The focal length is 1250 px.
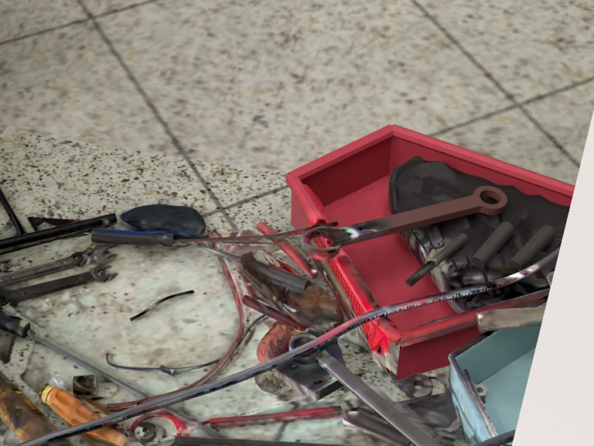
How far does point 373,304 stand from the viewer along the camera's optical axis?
119.6 cm

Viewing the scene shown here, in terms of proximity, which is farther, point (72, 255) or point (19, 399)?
point (72, 255)

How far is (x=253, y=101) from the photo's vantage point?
1523 mm

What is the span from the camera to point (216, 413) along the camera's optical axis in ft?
3.921

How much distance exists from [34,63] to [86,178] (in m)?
0.227

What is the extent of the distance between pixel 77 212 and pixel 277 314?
272 mm

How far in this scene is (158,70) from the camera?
156.3cm

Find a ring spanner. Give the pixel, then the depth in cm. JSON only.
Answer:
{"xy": [456, 206], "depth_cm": 129.9}

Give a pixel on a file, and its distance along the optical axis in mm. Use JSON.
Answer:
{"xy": [165, 238], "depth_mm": 1336}

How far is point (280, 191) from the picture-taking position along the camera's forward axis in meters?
1.412

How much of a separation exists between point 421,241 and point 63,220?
394 mm

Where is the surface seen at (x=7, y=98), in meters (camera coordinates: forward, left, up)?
(1.520, 0.353, 0.151)

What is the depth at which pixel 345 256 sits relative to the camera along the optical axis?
124.0 cm

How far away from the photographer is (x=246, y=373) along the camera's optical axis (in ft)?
3.855

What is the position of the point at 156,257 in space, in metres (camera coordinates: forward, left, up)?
(1.337, 0.150, -0.037)

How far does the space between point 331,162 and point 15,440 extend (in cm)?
43.9

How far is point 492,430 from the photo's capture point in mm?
1089

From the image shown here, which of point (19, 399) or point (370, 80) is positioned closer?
point (19, 399)

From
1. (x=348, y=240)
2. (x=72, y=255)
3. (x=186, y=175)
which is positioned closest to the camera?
(x=348, y=240)

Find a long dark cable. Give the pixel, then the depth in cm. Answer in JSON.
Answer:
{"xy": [244, 375], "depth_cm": 117.4}
